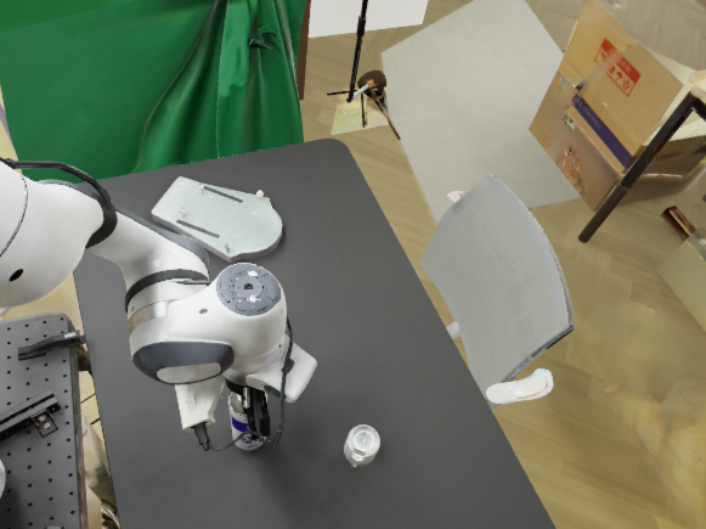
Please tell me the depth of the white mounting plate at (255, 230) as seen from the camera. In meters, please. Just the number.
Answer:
1.28
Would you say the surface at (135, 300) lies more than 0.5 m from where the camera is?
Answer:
yes
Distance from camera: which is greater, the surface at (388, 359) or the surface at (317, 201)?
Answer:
surface at (317, 201)
